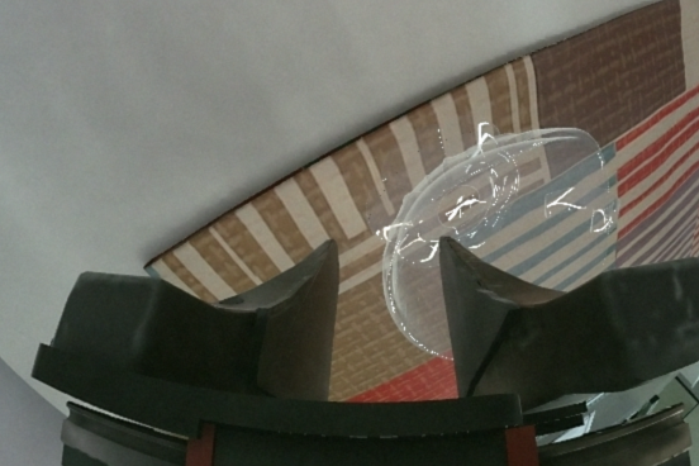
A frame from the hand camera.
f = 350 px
- Which way, and how far, should the hand shift sideways to be centered on the surface at (82, 33) in millimeters?
= left: 151
- Tell me which way, left or right, the TCP should go for the surface at (550, 76).
= right
- Would the gripper still be short of the surface at (550, 76) after advancing 200 mm in the direction it points?
= No.
- Depth estimate for the surface at (82, 33), please. Answer in millimeters.
= 109
